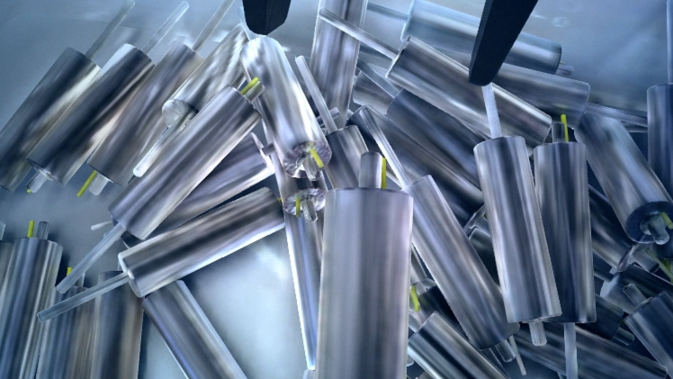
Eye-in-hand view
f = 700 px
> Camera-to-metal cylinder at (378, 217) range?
0.107 m
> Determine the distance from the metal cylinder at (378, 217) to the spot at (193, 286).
0.132 m
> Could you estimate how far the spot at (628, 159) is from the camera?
0.199 m
